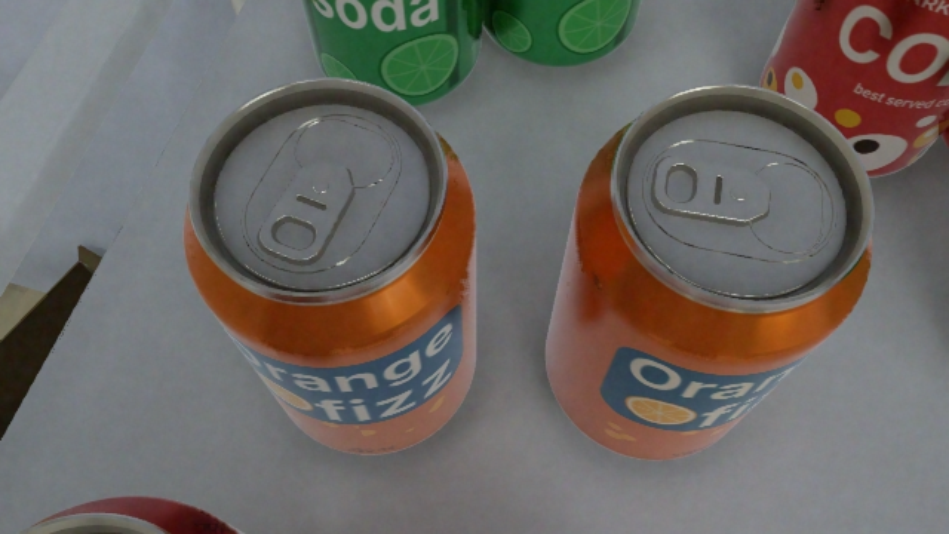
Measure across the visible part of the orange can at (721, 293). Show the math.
Actual span ≈ 6.3 cm
Opposite edges: (593, 157), (793, 370)
Span in pixels = sqrt((793 - 593)^2 + (370 - 157)^2) = 292 px
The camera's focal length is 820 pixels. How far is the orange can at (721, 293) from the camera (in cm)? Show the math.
Distance = focal length * actual span / span in pixels = 820 * 6.3 / 292 = 17.7 cm
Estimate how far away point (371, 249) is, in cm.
16.9
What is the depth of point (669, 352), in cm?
17.4
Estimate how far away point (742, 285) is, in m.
0.166
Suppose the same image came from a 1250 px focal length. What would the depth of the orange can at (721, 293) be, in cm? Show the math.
Distance = focal length * actual span / span in pixels = 1250 * 6.3 / 292 = 27.0 cm
